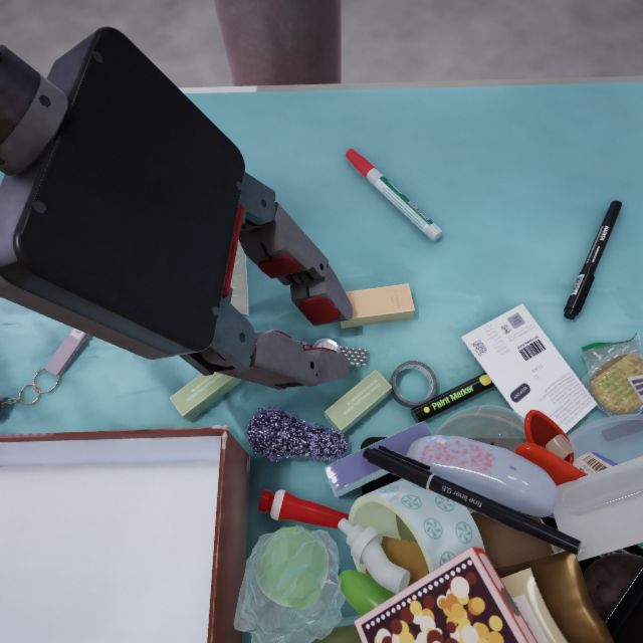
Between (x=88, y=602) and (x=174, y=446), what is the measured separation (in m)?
0.142

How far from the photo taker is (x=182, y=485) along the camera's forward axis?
41.1 centimetres

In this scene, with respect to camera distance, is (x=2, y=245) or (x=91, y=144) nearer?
(x=2, y=245)

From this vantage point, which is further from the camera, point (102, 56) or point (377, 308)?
point (377, 308)

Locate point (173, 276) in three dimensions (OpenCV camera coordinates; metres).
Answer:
(-0.078, -0.023, 0.262)

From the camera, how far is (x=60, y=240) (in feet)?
0.694

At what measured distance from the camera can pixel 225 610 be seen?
1.038ft

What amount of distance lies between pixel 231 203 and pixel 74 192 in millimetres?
107

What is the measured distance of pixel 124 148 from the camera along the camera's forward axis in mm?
248

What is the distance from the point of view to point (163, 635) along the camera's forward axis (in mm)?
369

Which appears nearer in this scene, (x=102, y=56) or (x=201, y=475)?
(x=102, y=56)

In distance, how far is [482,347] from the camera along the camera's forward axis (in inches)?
16.91

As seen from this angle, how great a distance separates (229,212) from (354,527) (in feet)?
0.742

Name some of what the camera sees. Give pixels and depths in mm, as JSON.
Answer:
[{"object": "white printed card", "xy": [502, 350], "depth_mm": 431}, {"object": "green white marker", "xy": [414, 214], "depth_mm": 498}, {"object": "black pen", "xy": [501, 512], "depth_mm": 285}]

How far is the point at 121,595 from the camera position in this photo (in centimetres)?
38.1

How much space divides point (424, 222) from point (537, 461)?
25.8cm

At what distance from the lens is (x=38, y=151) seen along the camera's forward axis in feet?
0.707

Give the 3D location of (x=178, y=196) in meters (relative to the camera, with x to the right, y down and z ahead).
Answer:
(-0.078, -0.068, 0.274)
